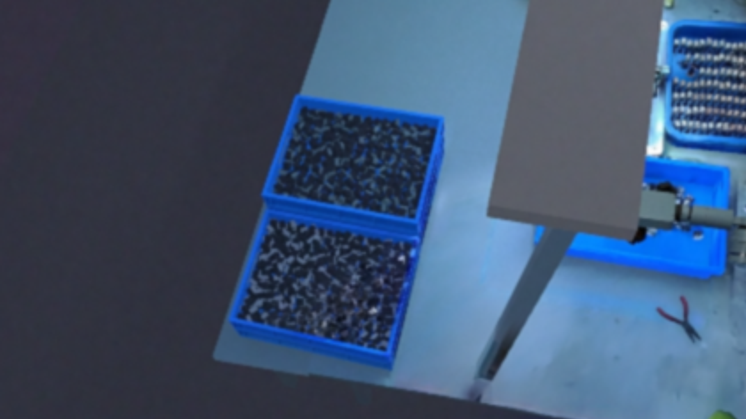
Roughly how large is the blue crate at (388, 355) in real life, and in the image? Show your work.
Physical span ≈ 40.9 cm
Edge pixels: (247, 265), (406, 301)
Span in the image = √((406 − 247)² + (301 − 265)²) = 163 px
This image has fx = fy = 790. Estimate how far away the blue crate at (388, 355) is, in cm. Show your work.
Distance from the camera = focal length × physical span / span in the image = 790 × 40.9 / 163 = 198.2 cm
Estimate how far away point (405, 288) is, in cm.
188.7
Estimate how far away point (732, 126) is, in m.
2.04
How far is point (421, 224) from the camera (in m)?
2.02
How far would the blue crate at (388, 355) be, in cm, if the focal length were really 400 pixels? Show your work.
Distance from the camera = focal length × physical span / span in the image = 400 × 40.9 / 163 = 100.4 cm
